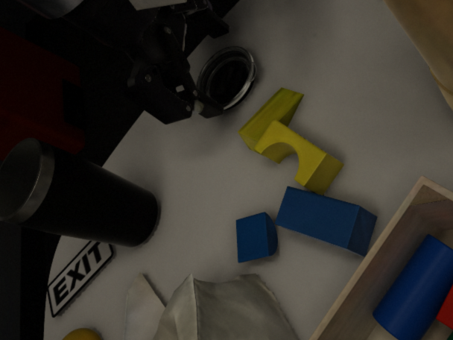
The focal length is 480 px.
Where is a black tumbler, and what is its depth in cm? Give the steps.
Location: (39, 186)
Endpoints: (66, 236), (86, 160)
Apparent size = √((86 − 66)² + (236 − 160)²) = 79 px
Physical size ≈ 6.7 cm
Distance from the camera = focal length × physical size ÷ apparent size = 480 × 6.7 ÷ 79 = 40.7 cm
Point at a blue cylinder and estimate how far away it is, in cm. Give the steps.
Location: (421, 282)
Endpoints: (391, 334), (451, 248)
Apparent size = √((451 − 391)² + (334 − 248)²) = 105 px
Physical size ≈ 6.0 cm
Distance from the camera = focal length × physical size ÷ apparent size = 480 × 6.0 ÷ 105 = 27.4 cm
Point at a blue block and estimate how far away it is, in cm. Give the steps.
Location: (317, 208)
Endpoints: (281, 203), (371, 234)
Apparent size = √((371 − 281)² + (234 − 203)²) = 95 px
Physical size ≈ 6.6 cm
Distance from the camera = focal length × physical size ÷ apparent size = 480 × 6.6 ÷ 95 = 33.3 cm
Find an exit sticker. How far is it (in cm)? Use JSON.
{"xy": [86, 271], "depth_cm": 50.3}
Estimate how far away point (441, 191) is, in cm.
25.5
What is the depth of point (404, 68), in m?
0.370
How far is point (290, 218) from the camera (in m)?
0.344
